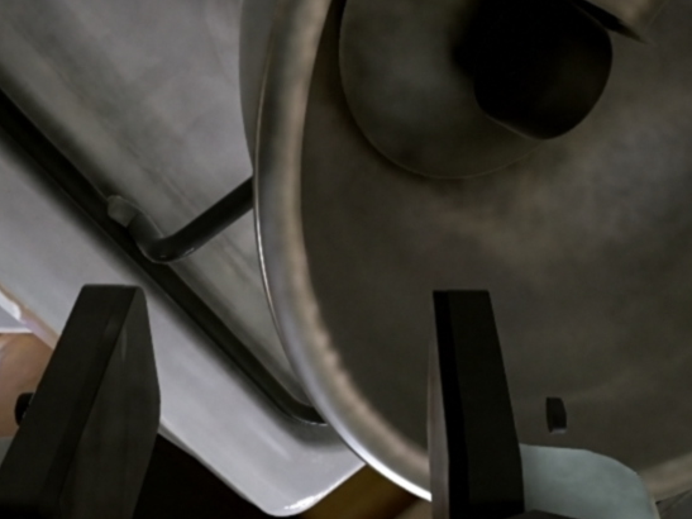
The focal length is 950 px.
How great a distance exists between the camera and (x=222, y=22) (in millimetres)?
268

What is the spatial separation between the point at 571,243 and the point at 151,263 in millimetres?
116

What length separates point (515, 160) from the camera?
25.3 centimetres

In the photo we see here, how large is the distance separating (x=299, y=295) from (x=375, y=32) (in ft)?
0.310

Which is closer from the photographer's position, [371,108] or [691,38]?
[371,108]

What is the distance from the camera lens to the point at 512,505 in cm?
8.1

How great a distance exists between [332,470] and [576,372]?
0.130 meters

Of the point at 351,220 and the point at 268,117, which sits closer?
the point at 268,117

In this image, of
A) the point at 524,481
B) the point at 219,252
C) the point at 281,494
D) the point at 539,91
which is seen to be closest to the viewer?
the point at 524,481

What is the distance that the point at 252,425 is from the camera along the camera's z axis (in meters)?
0.312

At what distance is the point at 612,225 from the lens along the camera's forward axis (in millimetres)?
257

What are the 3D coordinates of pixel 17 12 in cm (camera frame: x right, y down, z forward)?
(-8.3, -6.2, 24.6)

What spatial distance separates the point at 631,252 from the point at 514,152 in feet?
0.137

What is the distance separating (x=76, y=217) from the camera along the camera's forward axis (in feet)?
0.838

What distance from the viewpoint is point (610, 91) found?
25.9 cm

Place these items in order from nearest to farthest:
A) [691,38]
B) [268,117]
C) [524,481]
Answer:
[524,481] < [268,117] < [691,38]

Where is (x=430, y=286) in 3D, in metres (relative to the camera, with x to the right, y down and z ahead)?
(0.021, 0.007, 0.238)

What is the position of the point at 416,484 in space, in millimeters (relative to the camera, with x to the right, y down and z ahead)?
(13, 41, 173)

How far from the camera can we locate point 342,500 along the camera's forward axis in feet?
5.604

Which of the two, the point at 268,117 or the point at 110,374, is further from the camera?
the point at 268,117

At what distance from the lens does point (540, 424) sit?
0.212 m

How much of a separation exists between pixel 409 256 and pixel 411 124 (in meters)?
0.033

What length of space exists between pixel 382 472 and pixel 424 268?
81mm
